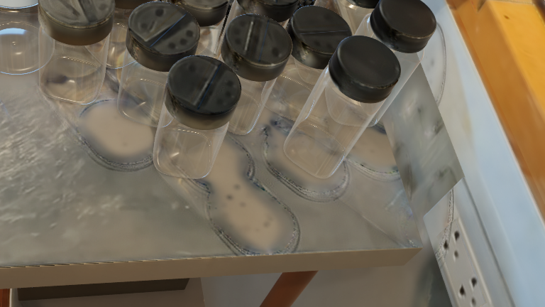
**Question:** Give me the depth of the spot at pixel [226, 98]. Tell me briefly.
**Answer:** Close to 17.7 in.

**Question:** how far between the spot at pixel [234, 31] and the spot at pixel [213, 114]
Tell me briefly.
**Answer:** My estimate is 3.2 in.

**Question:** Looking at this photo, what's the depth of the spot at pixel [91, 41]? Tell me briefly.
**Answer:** Its depth is about 18.2 in.

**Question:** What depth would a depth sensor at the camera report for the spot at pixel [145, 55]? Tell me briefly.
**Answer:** 18.1 in.

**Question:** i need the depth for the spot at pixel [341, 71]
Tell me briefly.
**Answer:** About 18.1 in.

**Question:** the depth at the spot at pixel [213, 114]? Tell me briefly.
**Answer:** The spot at pixel [213, 114] sits about 17.3 in away.

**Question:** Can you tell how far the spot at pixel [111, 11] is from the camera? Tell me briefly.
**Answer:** 18.2 in from the camera.

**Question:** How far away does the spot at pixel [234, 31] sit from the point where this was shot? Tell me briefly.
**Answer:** Maybe 19.2 in.

